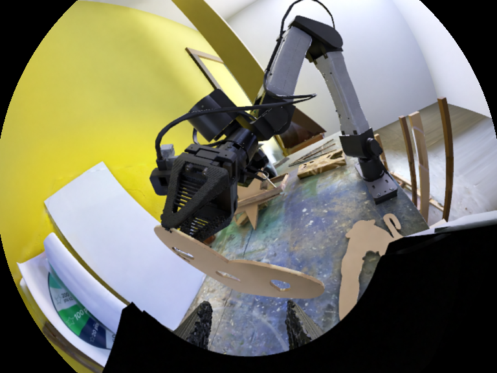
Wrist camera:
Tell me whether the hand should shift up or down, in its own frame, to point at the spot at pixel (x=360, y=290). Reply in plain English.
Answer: In gripper coordinates, pointing straight at the spot at pixel (x=360, y=290) requires the gripper to move down.
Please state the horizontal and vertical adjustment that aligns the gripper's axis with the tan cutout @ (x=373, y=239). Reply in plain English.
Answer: In gripper coordinates, pointing the fingers straight at the tan cutout @ (x=373, y=239) calls for a shift of 254 mm to the right and 74 mm down.
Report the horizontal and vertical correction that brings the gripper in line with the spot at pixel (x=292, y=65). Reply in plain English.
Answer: I'd say 81 mm to the right and 250 mm up.
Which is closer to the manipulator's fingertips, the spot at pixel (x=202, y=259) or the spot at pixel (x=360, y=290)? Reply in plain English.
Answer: Pretty sure it's the spot at pixel (x=202, y=259).
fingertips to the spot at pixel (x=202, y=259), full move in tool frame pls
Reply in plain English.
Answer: Using the gripper's own axes, the move from the fingertips to the spot at pixel (x=202, y=259) is 50 mm to the left, 20 mm down and 78 mm forward.
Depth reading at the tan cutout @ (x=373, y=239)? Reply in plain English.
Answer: 281 mm or so.
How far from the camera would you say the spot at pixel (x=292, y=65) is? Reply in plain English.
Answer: Approximately 259 mm.
